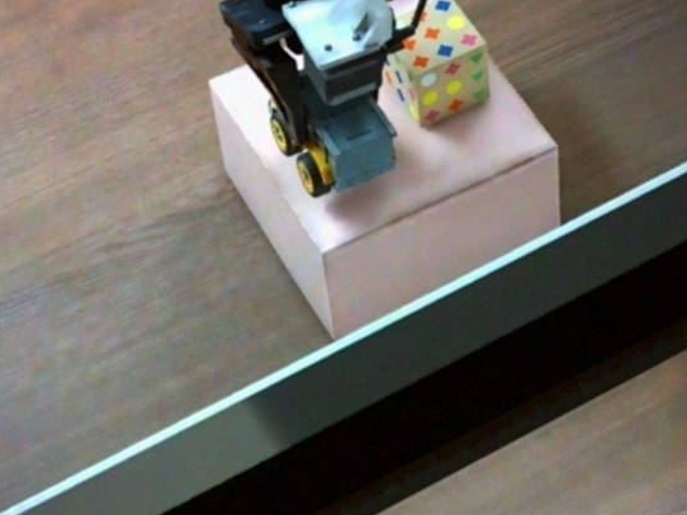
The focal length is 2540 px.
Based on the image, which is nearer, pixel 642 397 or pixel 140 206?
pixel 642 397

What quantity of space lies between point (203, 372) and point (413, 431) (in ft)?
1.731

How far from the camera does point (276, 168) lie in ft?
5.726

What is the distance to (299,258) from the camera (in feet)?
5.795

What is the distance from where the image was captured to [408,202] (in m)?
1.717

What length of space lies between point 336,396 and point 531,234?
1.774 ft

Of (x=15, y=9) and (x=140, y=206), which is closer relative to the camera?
(x=140, y=206)

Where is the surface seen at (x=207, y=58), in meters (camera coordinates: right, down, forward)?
(-0.105, -0.152, 1.951)

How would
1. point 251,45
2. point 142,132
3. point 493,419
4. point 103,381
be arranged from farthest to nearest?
point 142,132 > point 103,381 > point 251,45 > point 493,419

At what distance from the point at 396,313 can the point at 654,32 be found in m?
0.674

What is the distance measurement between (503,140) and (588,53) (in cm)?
20.6

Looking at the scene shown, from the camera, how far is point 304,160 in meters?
1.689

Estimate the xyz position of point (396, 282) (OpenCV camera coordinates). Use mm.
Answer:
(36, 17, 1759)

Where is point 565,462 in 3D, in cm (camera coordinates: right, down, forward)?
(14.9, 13.7, 170.2)

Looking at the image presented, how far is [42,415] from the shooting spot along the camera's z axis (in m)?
1.761

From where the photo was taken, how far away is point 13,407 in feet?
5.799

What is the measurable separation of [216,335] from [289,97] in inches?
8.61

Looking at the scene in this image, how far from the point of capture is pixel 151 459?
126.5cm

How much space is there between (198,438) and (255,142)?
51.9cm

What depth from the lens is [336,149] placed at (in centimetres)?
165.0

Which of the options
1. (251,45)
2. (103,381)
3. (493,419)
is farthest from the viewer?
(103,381)

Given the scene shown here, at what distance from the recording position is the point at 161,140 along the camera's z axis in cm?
190.5
